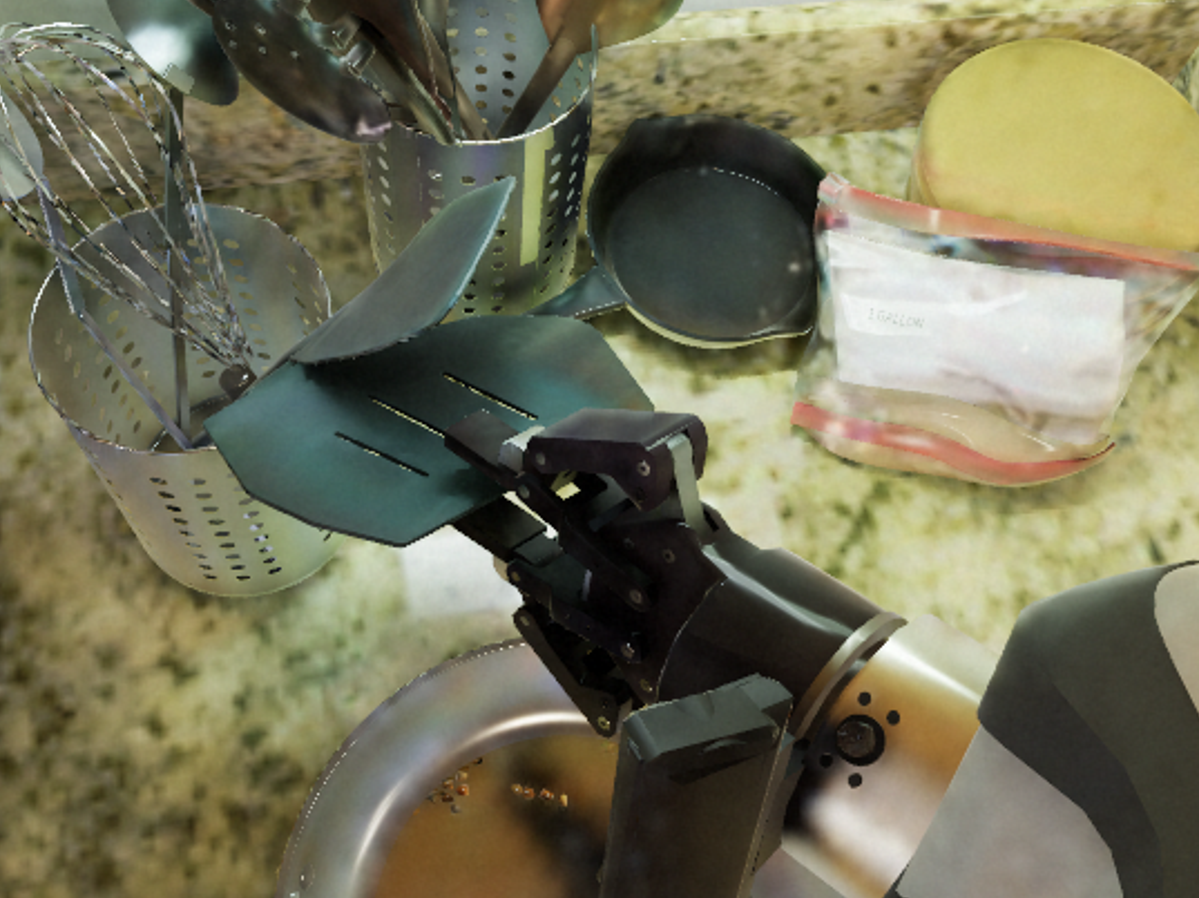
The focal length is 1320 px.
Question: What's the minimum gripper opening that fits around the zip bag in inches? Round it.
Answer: Best guess: 7 inches.

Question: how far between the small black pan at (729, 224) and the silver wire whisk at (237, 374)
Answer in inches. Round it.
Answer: Roughly 13 inches.

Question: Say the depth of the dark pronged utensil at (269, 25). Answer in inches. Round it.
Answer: It's 21 inches away.

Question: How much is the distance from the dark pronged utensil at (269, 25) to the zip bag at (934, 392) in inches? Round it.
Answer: approx 16 inches

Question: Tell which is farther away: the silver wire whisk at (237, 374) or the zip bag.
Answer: The zip bag is deeper.

